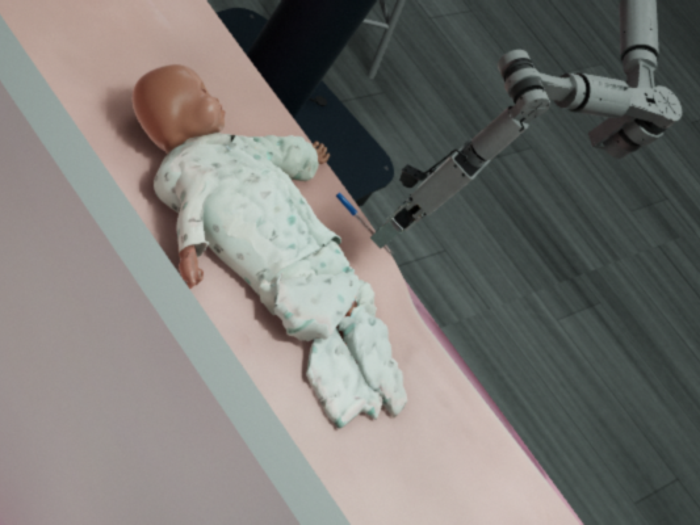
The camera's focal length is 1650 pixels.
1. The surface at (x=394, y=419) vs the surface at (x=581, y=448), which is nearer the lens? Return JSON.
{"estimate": "surface at (x=394, y=419)"}
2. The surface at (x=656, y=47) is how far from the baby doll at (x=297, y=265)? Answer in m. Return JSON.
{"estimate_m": 0.68}
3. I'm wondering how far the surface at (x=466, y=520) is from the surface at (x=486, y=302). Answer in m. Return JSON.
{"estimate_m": 1.56}
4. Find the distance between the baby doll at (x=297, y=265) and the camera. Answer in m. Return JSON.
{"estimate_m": 2.39}
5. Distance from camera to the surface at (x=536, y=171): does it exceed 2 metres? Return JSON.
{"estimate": true}
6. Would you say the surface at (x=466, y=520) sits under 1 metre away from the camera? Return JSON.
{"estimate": false}
